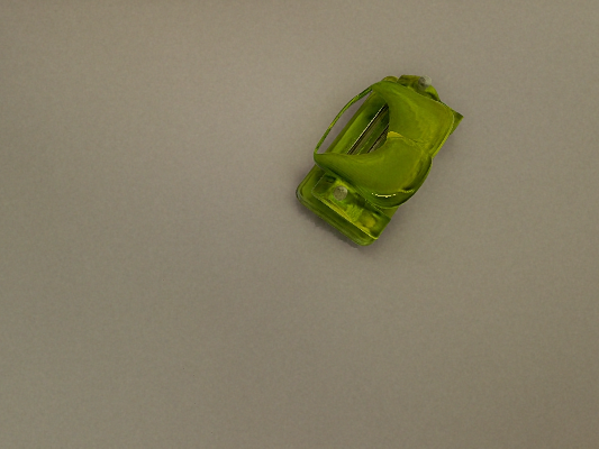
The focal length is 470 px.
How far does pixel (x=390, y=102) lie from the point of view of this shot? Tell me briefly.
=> Maybe 26 centimetres.
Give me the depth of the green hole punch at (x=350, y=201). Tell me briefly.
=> About 25 centimetres from the camera.
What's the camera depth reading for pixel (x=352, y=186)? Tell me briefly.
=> Roughly 25 centimetres from the viewpoint.
